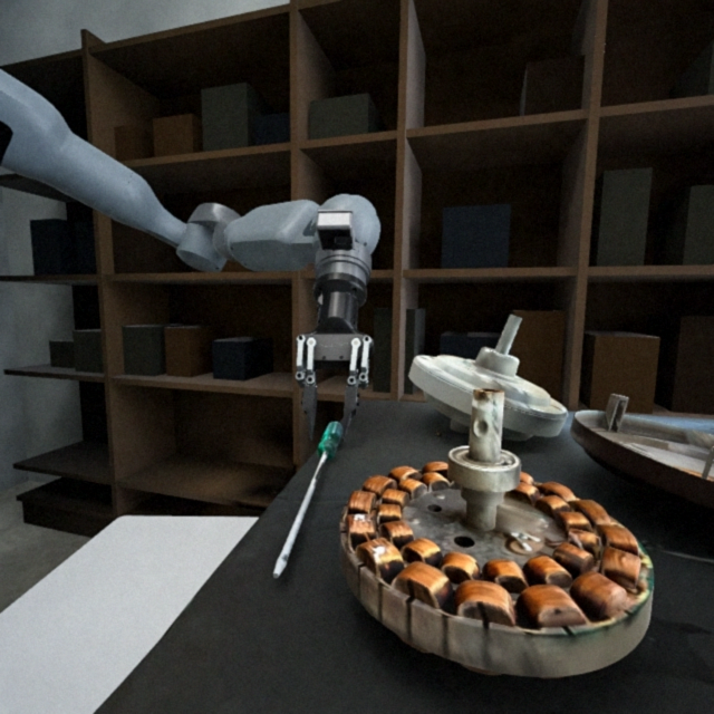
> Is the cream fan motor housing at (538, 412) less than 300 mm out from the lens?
No.
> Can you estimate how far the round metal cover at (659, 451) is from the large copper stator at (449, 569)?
343 mm.
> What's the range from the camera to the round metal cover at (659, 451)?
397 mm.
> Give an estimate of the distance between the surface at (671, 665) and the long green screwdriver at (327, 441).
290 mm.
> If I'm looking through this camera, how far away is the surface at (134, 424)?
1533 mm.
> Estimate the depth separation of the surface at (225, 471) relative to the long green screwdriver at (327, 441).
1150 mm.
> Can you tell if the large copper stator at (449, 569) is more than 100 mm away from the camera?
Yes.
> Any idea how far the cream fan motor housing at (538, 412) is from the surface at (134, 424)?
1515 mm.
